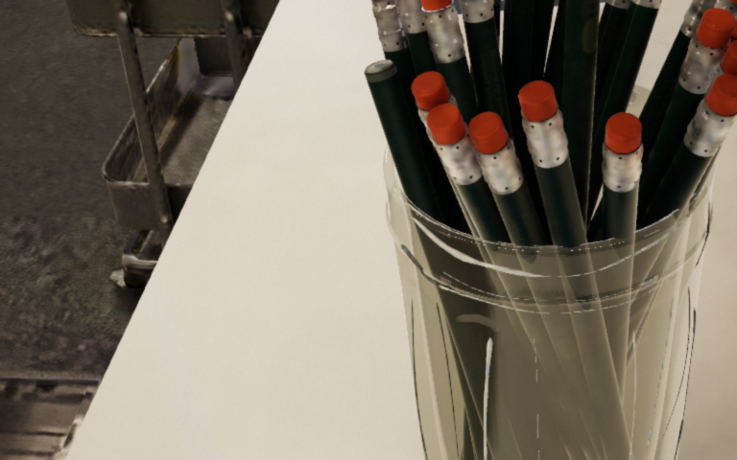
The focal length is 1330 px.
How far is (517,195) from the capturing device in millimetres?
276

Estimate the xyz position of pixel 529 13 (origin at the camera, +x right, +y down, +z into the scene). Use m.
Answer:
(0.040, -0.053, 0.328)

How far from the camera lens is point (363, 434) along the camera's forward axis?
1.468 ft

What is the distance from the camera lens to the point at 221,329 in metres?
0.498

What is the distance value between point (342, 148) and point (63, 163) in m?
1.451

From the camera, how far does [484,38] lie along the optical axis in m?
0.311

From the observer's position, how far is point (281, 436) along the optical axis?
45.0 centimetres

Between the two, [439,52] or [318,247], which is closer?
[439,52]

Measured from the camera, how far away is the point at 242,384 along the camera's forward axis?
0.472 meters

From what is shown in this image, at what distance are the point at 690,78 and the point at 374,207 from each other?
11.08 inches

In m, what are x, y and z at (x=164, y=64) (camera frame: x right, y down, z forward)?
(-0.279, -0.226, 1.824)

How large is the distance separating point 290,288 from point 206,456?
0.090 m

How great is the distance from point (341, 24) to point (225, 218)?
17.2 centimetres

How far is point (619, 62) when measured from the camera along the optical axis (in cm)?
33.0

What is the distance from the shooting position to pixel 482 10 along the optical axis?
1.009 feet

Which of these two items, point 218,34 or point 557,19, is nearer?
point 557,19

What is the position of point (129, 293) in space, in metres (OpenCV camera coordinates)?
(-0.307, 0.082, 1.709)

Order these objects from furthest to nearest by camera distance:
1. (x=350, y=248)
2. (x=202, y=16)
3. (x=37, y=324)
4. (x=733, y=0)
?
(x=37, y=324) → (x=202, y=16) → (x=350, y=248) → (x=733, y=0)

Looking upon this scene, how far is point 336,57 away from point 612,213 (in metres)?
0.392

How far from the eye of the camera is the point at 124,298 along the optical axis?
5.583 ft

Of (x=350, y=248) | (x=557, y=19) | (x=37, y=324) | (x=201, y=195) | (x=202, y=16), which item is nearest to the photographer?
(x=557, y=19)

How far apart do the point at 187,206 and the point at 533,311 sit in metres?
0.291

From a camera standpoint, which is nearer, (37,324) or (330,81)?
(330,81)
